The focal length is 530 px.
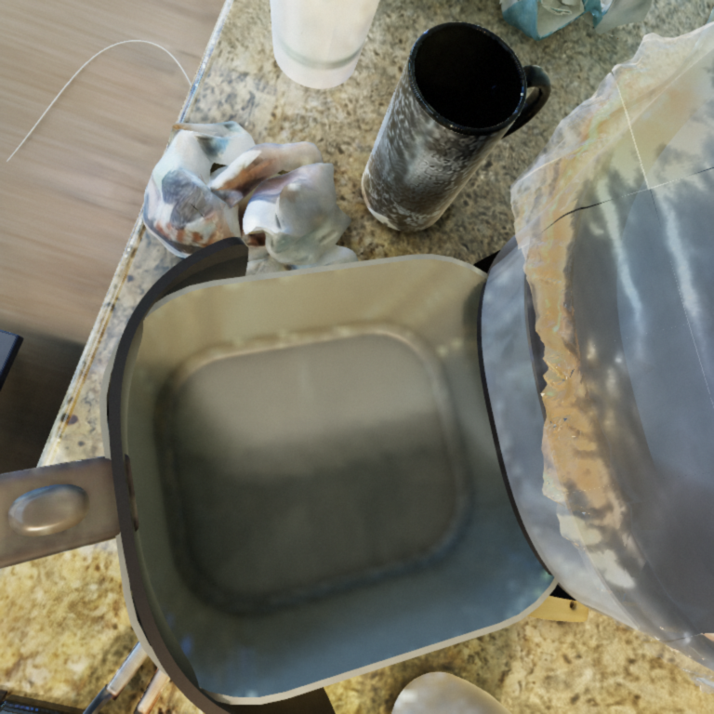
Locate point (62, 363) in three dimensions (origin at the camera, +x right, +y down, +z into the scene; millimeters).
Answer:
(-681, 14, 1228)

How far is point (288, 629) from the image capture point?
31.7cm

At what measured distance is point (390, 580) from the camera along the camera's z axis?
376 mm

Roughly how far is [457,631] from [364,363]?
206 mm

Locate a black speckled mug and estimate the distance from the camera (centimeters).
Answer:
(459, 90), 42.1 centimeters

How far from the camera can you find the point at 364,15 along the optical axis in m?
0.324

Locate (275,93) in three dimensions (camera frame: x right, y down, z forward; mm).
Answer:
(-77, -251, 504)

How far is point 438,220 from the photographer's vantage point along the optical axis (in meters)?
0.512

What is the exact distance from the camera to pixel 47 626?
1.264 feet

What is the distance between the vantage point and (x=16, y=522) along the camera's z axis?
8.42 inches

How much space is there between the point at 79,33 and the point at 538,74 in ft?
4.830

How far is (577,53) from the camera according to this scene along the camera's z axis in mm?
586

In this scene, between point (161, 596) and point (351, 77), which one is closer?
point (161, 596)

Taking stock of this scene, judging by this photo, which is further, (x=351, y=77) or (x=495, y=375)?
(x=351, y=77)

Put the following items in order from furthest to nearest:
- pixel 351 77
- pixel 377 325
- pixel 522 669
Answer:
1. pixel 351 77
2. pixel 522 669
3. pixel 377 325

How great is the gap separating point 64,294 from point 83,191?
0.873 ft

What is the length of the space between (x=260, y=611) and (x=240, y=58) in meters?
0.481

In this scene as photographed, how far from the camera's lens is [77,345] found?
1.242 meters
